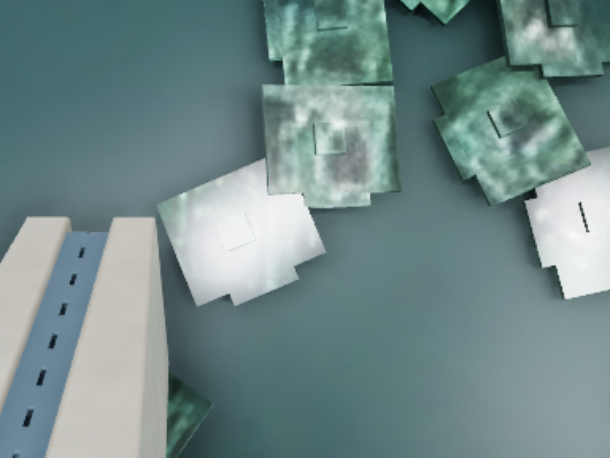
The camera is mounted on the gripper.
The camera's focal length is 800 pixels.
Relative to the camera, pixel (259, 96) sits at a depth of 0.10 m.
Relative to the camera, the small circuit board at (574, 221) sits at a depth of 0.09 m.
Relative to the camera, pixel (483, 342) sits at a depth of 0.09 m.
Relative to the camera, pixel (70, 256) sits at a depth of 0.07 m.
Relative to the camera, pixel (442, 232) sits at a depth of 0.10 m.
